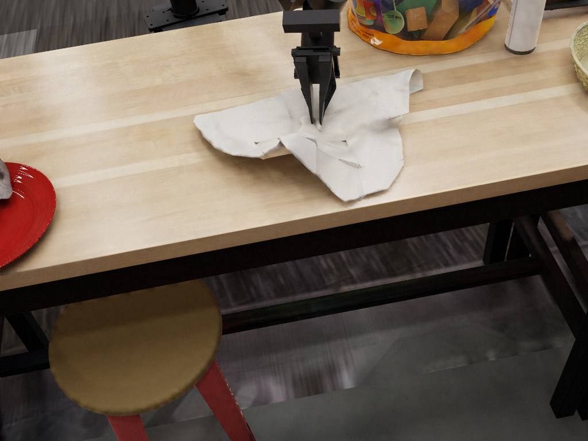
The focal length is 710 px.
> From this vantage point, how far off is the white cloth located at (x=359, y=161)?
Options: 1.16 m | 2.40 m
1.16 m
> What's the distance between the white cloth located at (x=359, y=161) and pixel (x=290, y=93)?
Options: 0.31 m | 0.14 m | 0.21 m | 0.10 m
0.21 m
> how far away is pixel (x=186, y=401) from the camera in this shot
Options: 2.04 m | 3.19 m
2.04 m
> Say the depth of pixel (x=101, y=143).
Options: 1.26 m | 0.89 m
1.26 m
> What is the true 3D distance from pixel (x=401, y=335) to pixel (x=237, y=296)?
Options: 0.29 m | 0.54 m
0.54 m
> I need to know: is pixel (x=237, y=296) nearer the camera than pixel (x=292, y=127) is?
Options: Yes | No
No
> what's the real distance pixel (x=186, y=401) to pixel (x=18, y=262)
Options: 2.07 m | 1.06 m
1.06 m
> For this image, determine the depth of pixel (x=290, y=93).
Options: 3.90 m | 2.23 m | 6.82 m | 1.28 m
1.28 m
